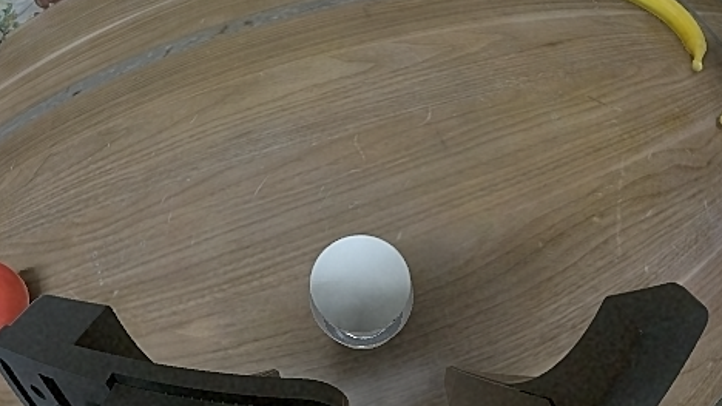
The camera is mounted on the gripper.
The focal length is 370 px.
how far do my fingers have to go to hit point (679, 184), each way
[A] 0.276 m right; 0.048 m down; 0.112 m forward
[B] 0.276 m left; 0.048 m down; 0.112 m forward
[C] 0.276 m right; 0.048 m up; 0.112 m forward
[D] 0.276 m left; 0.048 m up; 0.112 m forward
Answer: [C]
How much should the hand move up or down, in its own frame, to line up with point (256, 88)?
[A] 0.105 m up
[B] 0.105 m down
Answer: [A]
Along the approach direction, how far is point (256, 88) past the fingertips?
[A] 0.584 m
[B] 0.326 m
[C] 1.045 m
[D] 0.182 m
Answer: [D]
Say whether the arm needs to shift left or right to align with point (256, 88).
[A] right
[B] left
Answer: [B]
